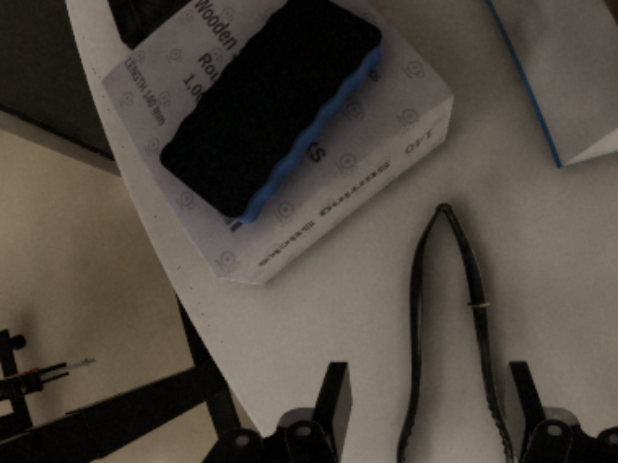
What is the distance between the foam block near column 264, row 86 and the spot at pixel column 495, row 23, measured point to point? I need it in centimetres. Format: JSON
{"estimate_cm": 17.6}
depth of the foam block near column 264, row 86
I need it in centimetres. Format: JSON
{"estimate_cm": 19.4}
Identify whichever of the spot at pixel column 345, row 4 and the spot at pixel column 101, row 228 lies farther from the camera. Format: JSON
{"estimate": "spot at pixel column 101, row 228"}
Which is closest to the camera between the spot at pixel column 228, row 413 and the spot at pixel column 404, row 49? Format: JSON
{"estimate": "spot at pixel column 404, row 49"}
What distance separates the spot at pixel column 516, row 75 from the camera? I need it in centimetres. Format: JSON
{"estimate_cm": 25.7}
